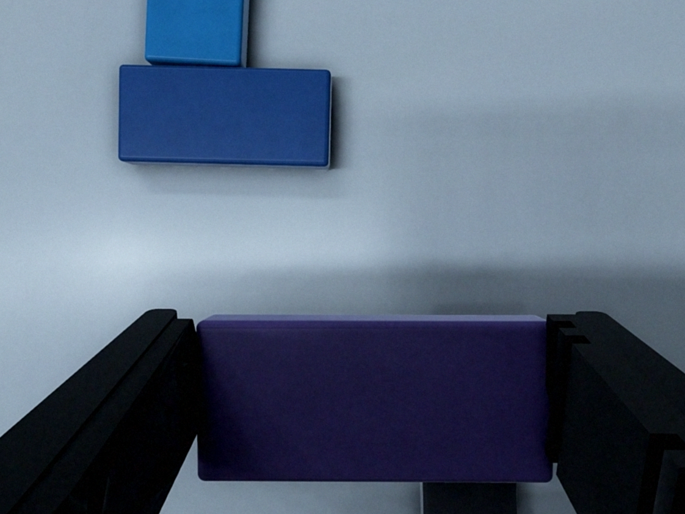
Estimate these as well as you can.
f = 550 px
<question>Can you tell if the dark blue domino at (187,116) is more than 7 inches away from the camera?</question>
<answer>No.</answer>
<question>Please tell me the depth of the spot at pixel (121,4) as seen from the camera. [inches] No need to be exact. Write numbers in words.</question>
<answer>Five inches.</answer>
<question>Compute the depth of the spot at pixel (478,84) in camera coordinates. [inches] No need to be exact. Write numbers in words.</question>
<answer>Five inches.</answer>
